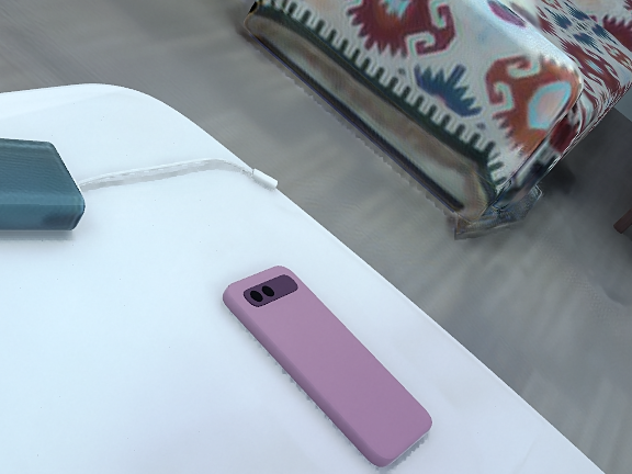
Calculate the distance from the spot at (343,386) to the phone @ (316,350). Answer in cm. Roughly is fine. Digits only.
3

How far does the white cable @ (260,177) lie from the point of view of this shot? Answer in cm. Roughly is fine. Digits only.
77

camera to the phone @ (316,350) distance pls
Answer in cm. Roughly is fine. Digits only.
63

